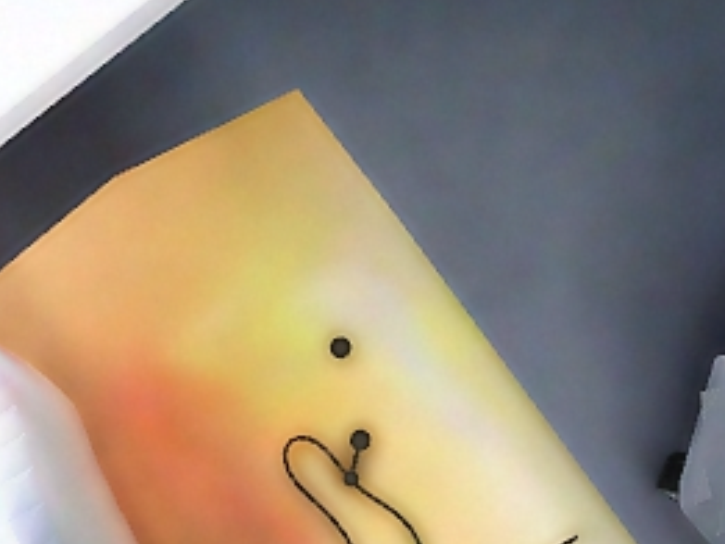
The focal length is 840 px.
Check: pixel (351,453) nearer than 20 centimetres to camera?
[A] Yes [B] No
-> [B]
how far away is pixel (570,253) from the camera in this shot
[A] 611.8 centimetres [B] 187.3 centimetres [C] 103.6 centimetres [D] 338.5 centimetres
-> [C]
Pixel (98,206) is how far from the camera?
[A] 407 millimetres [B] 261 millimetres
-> [A]
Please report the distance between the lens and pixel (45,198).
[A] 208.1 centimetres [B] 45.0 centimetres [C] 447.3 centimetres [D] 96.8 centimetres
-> [D]
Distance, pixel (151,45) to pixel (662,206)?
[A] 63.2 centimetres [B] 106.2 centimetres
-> [A]
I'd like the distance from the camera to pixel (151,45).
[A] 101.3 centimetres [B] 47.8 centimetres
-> [A]
